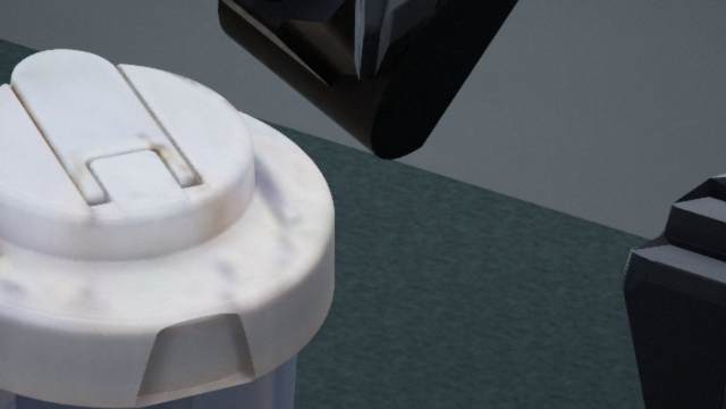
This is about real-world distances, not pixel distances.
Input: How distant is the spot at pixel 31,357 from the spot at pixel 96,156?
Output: Approx. 1.7 inches.
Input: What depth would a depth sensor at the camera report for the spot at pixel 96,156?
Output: Approx. 17.0 inches.
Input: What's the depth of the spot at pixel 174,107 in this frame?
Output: Approx. 17.6 inches.
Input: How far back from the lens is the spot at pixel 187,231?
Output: Approx. 16.7 inches.
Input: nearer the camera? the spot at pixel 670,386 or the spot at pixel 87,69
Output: The spot at pixel 670,386.
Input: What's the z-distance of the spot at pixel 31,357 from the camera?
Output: Approx. 16.2 inches.
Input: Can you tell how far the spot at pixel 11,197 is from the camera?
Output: Approx. 16.5 inches.
